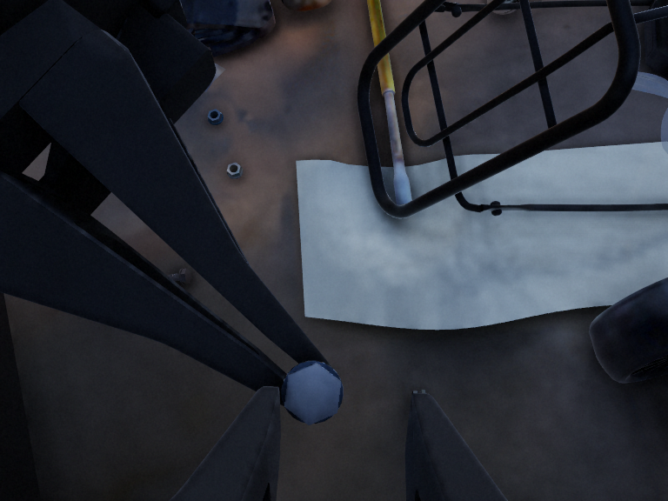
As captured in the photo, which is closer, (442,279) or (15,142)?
(15,142)

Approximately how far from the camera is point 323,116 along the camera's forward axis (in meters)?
0.533

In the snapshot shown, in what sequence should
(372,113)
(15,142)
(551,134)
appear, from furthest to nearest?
1. (372,113)
2. (551,134)
3. (15,142)

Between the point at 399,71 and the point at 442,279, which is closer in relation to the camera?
the point at 442,279

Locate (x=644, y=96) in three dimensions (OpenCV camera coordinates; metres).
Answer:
(0.247, -0.123, 0.521)

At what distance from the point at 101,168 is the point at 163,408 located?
37.8 centimetres

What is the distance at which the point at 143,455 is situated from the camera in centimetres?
45.3

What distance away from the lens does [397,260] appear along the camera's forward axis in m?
0.475

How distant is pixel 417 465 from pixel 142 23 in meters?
0.126

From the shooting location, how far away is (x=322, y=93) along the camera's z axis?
1.774 feet

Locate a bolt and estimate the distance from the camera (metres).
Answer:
(323, 397), 0.122 metres

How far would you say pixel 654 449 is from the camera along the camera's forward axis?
17.09 inches

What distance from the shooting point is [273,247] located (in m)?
0.498

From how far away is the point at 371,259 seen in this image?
47.7 cm

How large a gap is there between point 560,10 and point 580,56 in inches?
1.88

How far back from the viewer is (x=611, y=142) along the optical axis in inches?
20.07

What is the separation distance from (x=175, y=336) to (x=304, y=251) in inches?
14.51

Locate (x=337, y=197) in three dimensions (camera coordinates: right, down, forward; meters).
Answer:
(0.002, -0.041, 0.504)
